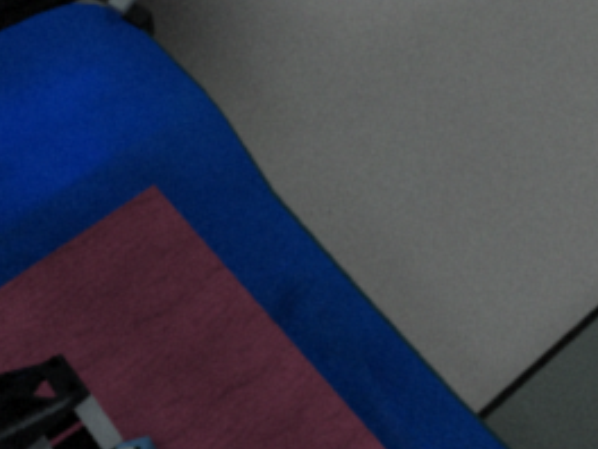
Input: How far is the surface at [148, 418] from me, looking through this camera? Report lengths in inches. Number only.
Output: 27.2
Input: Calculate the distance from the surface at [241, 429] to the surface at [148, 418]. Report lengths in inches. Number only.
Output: 2.5
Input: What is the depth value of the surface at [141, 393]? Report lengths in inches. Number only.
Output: 27.4
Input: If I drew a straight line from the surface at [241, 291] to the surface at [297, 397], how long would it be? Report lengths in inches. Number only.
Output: 3.6
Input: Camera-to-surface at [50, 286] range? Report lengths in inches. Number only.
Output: 28.5
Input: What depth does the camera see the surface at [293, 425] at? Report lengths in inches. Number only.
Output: 27.3
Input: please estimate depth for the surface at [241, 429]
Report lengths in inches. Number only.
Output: 27.2
